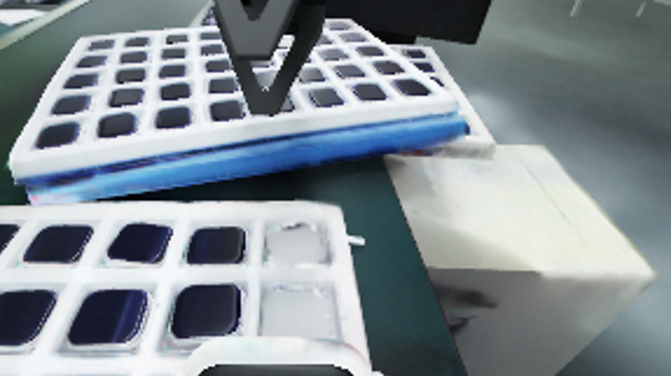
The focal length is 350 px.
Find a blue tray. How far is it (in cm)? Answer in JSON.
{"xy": [356, 143], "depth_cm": 38.7}
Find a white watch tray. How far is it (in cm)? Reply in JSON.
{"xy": [298, 293], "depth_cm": 24.8}
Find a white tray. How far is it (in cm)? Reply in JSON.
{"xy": [50, 166], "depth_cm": 32.5}
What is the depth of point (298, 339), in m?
0.082
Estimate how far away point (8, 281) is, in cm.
23.9
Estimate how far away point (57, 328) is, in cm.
21.4
